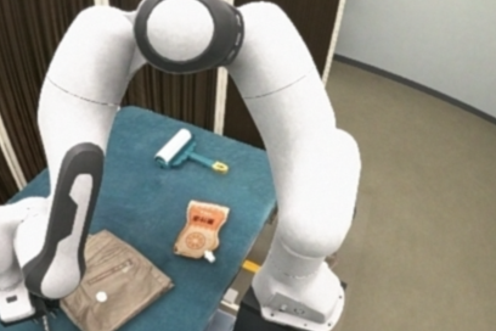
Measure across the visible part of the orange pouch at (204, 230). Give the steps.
Actual size: about 8.5 cm
Edges: (186, 225), (217, 235)
Size in the image = sqrt((217 - 186)^2 + (235 - 225)^2) = 33 px
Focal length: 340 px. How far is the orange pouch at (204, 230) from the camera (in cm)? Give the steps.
Depth = focal length * actual size / size in the image = 340 * 8.5 / 33 = 87.6 cm
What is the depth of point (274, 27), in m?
0.38
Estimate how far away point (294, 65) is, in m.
0.39
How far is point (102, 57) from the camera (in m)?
0.37
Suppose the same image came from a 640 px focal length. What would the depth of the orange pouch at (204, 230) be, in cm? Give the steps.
Depth = focal length * actual size / size in the image = 640 * 8.5 / 33 = 164.8 cm
